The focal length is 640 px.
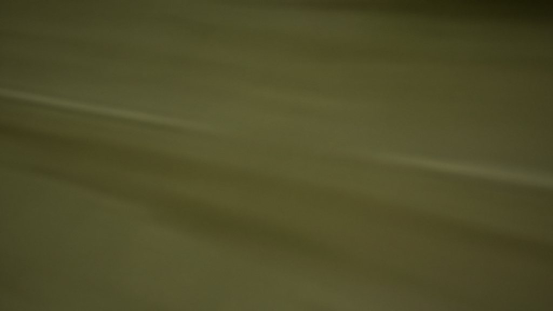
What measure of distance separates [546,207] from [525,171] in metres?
0.01

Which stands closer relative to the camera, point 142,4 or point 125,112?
point 125,112

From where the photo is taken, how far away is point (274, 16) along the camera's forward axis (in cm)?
27.7

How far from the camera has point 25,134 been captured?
271 millimetres

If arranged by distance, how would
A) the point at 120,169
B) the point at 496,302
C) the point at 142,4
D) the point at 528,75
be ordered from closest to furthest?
the point at 496,302
the point at 528,75
the point at 120,169
the point at 142,4

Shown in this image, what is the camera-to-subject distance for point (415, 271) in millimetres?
188

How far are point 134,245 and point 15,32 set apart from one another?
159 mm

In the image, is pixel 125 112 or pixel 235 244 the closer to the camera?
pixel 235 244

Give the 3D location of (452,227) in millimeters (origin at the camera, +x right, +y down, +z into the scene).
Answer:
(53, 22, 194)

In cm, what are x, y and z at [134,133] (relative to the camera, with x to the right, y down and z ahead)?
(-5.6, -0.9, 25.4)

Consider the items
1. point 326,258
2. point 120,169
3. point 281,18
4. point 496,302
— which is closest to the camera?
point 496,302

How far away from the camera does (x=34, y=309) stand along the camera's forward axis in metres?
0.21

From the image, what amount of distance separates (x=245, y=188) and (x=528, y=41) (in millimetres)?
115

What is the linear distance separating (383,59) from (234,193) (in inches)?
3.04

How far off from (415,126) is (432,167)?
19mm

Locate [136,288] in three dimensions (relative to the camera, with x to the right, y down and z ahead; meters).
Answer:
(-0.045, 0.043, 0.209)

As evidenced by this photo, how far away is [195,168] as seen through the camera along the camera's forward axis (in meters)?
0.23

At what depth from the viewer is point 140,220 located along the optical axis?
0.744 ft

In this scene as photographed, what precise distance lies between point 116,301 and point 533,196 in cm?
13.4

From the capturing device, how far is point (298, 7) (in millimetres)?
276

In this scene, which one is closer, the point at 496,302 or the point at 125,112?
the point at 496,302

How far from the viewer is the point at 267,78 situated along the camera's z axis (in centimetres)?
25.4

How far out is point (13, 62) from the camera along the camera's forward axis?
30.5cm
